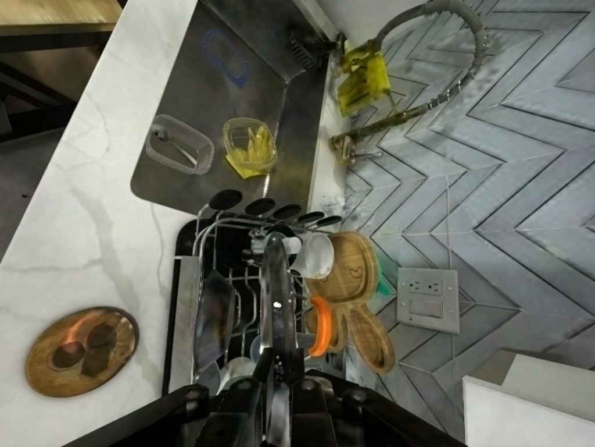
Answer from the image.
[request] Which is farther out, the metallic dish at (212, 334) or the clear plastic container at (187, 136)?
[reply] the clear plastic container
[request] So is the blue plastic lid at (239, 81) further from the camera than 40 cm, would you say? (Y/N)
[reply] Y
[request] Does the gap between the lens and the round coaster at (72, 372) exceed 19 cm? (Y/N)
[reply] Y
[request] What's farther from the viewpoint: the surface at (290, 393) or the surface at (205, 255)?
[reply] the surface at (205, 255)
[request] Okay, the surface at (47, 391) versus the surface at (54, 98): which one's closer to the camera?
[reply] the surface at (47, 391)
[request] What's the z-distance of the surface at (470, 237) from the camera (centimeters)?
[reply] approximately 48.8 cm
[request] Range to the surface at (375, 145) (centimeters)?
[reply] approximately 73.3 cm
